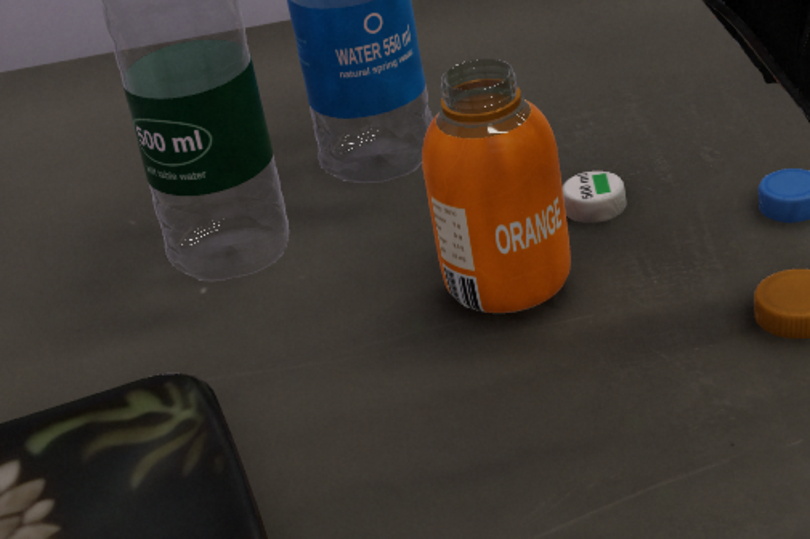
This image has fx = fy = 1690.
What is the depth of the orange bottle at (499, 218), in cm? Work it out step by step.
Real size ≈ 11.7 cm
Edge pixels: (473, 59), (515, 311)
Size in pixels = √((515 − 473)² + (311 − 59)²) = 255 px
Distance from the camera = focal length × real size / size in pixels = 1690 × 11.7 / 255 = 77.5 cm
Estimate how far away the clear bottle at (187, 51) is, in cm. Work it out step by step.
Real size ≈ 6.0 cm
Edge pixels: (120, 68), (245, 37)
Size in pixels = √((245 − 120)² + (68 − 37)²) = 129 px
Distance from the camera = focal length × real size / size in pixels = 1690 × 6.0 / 129 = 78.6 cm
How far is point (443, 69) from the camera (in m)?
1.030
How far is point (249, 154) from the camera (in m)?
0.821
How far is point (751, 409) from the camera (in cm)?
70.9
